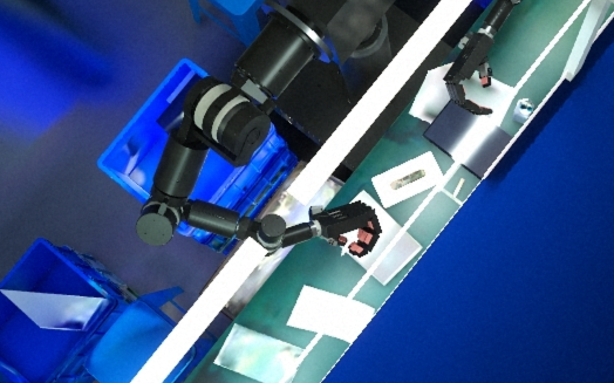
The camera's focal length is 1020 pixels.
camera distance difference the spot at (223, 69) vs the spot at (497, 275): 138cm
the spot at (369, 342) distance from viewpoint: 262cm
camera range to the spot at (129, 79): 402cm
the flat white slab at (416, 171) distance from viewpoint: 305cm
